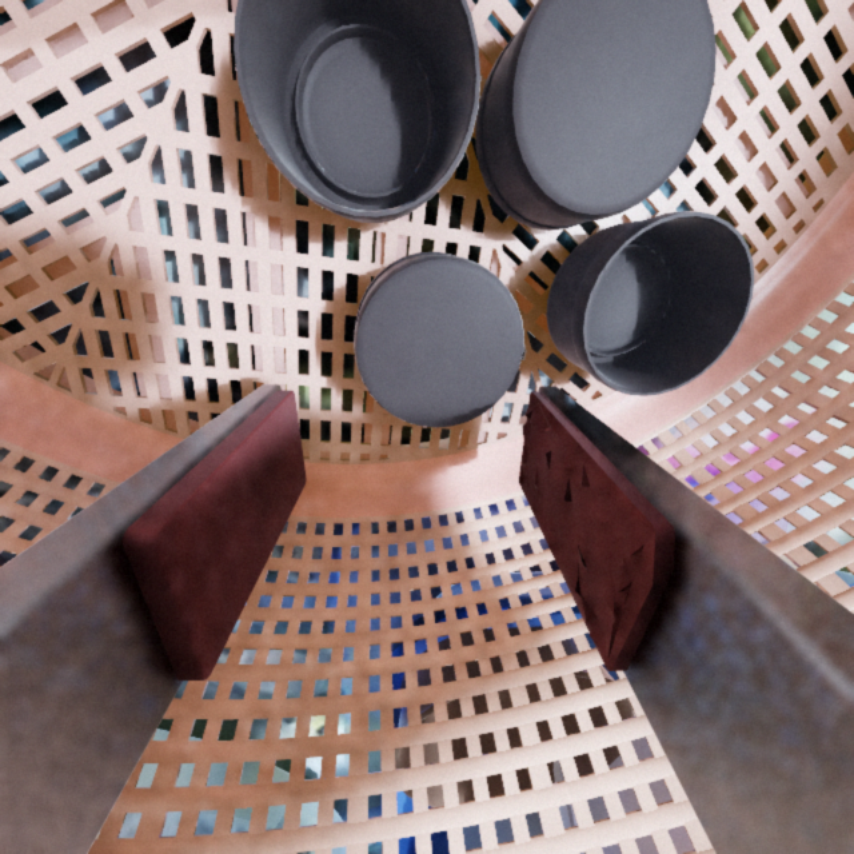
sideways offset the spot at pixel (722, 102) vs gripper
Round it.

right 0.06 meters

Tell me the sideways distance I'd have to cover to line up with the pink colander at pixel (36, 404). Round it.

left 0.08 meters

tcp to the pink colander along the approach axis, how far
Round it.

0.01 meters

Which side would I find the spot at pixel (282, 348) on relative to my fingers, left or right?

left

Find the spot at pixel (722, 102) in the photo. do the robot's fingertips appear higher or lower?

lower

